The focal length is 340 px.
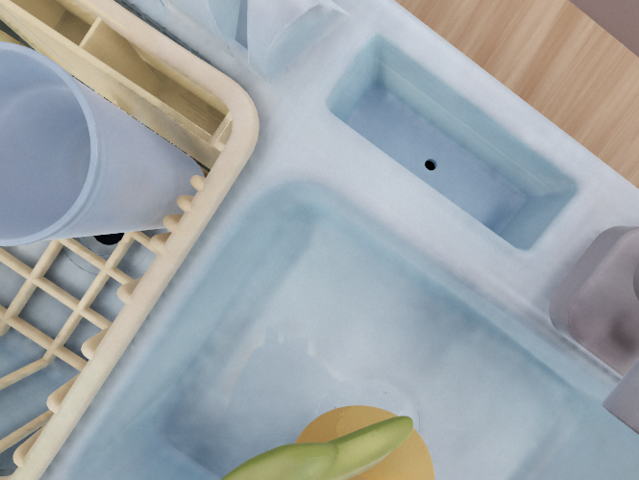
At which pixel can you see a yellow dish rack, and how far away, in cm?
(111,37), 13.8 cm

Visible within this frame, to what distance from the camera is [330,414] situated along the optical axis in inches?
3.84

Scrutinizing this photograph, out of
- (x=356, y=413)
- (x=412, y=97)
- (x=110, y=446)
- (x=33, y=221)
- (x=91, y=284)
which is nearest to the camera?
(x=356, y=413)

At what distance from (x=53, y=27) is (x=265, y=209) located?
12.6cm

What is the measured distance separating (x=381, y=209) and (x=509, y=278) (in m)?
0.055

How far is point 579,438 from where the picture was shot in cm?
15.5

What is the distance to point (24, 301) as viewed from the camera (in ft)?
0.659

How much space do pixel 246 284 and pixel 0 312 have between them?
0.422 ft

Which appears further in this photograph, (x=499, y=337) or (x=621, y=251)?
(x=499, y=337)

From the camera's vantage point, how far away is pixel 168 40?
0.416 ft

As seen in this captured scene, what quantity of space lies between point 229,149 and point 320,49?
48 millimetres

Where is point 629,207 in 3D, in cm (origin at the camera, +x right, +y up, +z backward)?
(11.6, 1.2, -11.1)

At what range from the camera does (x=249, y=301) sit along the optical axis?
0.187m

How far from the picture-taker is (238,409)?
193mm

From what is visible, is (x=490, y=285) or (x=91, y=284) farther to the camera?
(x=91, y=284)

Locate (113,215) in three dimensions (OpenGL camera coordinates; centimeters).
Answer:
(-5.8, 0.6, -11.1)

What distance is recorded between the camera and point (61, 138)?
0.134m

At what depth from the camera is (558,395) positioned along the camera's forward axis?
6.57 inches
